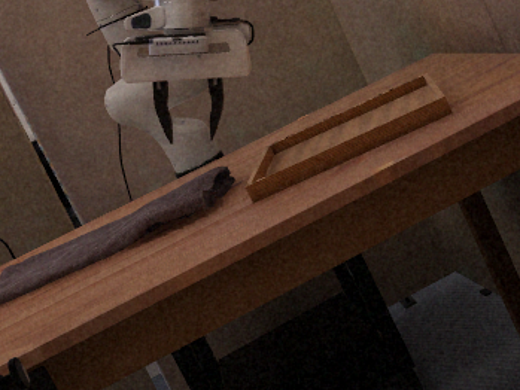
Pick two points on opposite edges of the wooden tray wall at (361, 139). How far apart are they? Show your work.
Real size: about 27.2 cm
Opposite edges: (253, 189), (441, 104)
Size in pixels = sqrt((441 - 253)^2 + (189 - 104)^2) = 206 px
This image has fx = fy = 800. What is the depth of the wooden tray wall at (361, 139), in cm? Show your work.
Depth = focal length * real size / size in pixels = 800 * 27.2 / 206 = 105.6 cm
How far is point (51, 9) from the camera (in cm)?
217.0
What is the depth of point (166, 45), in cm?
120.2
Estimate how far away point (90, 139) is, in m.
2.210
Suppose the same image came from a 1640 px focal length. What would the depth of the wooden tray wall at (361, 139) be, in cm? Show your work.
Depth = focal length * real size / size in pixels = 1640 * 27.2 / 206 = 216.5 cm
